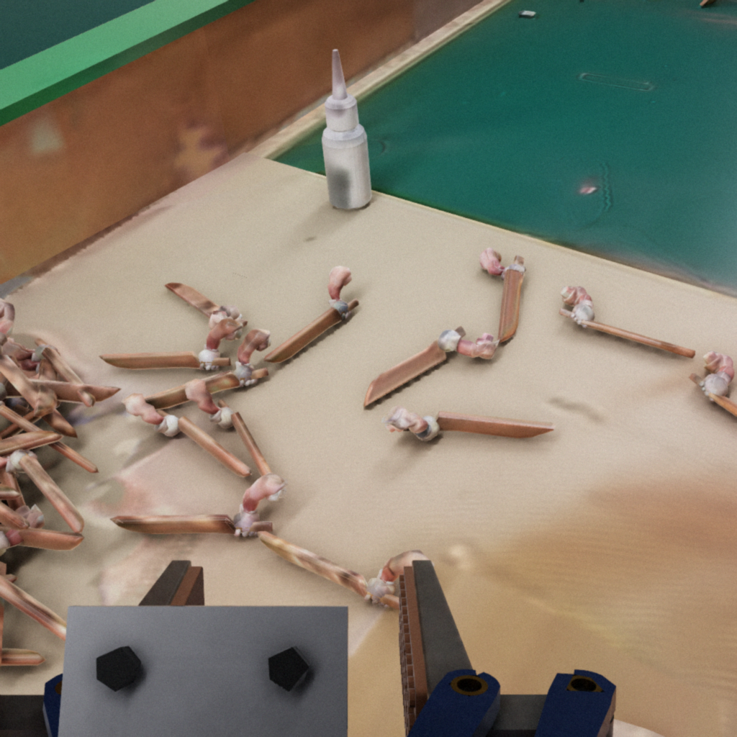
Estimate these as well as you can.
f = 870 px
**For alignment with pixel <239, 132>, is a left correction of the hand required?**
yes

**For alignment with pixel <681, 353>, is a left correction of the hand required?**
no

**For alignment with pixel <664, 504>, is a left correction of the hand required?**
no

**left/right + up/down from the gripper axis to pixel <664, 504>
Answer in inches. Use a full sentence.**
In the gripper's frame, pointing the fingers straight at pixel <664, 504> calls for a shift of 4.8 in to the right and 0.6 in down.

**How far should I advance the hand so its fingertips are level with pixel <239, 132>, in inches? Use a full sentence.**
Along where the gripper points, the separation between its tips and pixel <239, 132> is 14.4 in.

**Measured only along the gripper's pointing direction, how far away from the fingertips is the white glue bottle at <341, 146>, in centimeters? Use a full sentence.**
The axial distance from the jaws to the white glue bottle at <341, 146> is 28.0 cm.

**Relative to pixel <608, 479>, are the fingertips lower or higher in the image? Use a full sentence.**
The fingertips are lower in the image.

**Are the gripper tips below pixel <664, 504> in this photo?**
Yes.

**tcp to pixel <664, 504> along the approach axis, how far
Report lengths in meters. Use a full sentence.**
Pixel <664, 504> lies ahead of the gripper tips, along the gripper axis, by 0.109 m.

